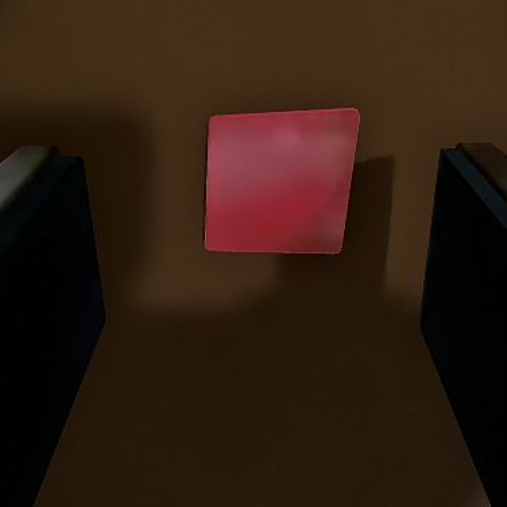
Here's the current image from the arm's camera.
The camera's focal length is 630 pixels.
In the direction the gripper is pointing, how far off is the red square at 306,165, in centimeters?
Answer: 2.1 cm
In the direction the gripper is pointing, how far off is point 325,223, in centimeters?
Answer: 2.1 cm
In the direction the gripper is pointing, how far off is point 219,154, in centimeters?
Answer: 2.1 cm
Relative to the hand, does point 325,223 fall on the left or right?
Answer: right
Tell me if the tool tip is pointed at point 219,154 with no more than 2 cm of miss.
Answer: yes
